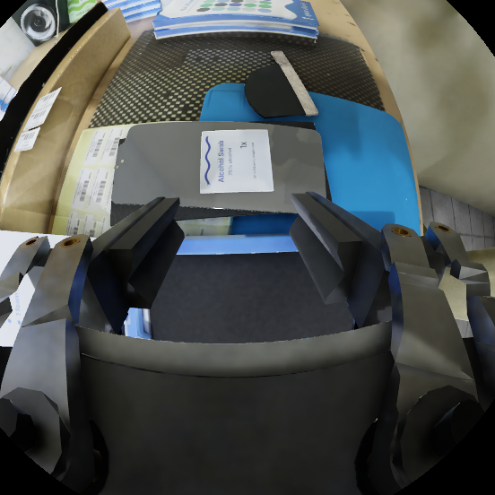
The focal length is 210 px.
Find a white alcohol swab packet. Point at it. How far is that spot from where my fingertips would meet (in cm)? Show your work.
Where the fingertips would meet: at (235, 213), depth ≈ 10.8 cm
White alcohol swab packet: at (222, 156), depth ≈ 14.9 cm
Forward = object depth − fingertip depth = 14.9 − 10.8 = 4.1 cm
Right of the fingertips ≈ -1.0 cm
Down from the fingertips ≈ -4.4 cm
Distance = √(forward² + right² + down²) = √(4.1² + (-1.0)² + (-4.4)²) = 6.1 cm
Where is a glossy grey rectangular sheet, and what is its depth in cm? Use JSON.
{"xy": [148, 158], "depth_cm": 15.2}
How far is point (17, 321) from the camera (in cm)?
8.7
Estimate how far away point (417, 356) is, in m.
0.014
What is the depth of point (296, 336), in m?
0.130
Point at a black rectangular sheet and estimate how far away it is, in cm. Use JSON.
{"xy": [186, 214], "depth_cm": 14.7}
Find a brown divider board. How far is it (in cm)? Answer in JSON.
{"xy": [82, 66], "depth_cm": 15.0}
